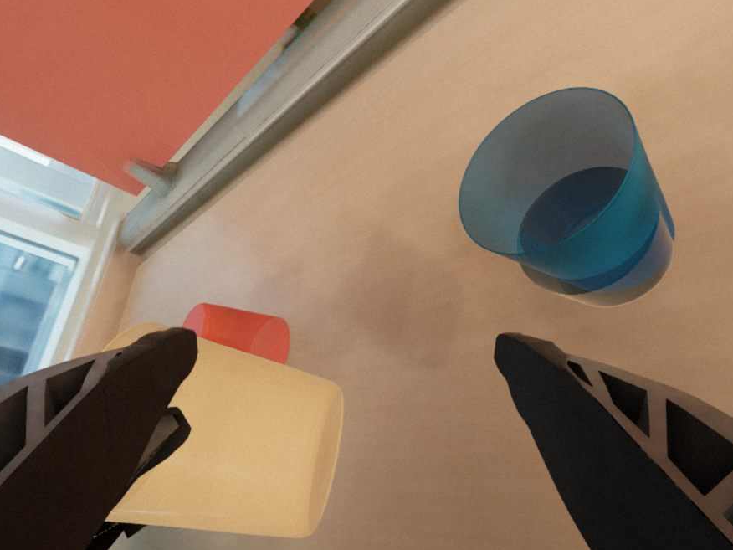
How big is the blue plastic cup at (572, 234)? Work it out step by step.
Real span ≈ 10.2 cm
Endpoints: (521, 106), (601, 307)
Span in the image = √((601 - 521)² + (307 - 106)²) = 216 px
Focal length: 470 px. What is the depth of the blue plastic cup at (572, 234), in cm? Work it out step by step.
Depth = focal length × real span / span in the image = 470 × 10.2 / 216 = 22.2 cm
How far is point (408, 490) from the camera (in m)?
0.29
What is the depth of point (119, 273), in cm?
101.1
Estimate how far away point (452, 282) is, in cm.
32.2
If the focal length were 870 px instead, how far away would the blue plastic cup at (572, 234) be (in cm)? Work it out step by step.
Depth = focal length × real span / span in the image = 870 × 10.2 / 216 = 41.1 cm
